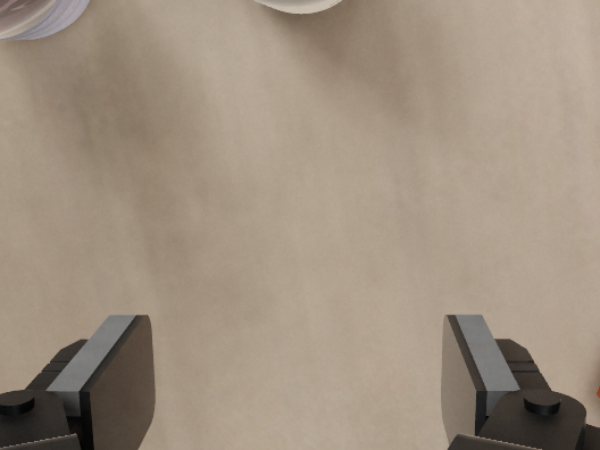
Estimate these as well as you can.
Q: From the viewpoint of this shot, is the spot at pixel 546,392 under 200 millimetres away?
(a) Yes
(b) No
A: a
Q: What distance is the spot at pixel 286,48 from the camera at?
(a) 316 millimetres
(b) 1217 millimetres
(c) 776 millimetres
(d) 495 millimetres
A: a
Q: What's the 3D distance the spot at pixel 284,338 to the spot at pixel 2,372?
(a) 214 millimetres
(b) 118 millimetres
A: b
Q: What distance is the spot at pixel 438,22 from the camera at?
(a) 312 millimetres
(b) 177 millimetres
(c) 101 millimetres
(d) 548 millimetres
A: a
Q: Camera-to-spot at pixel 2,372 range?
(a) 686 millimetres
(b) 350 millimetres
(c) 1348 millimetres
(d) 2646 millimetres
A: b
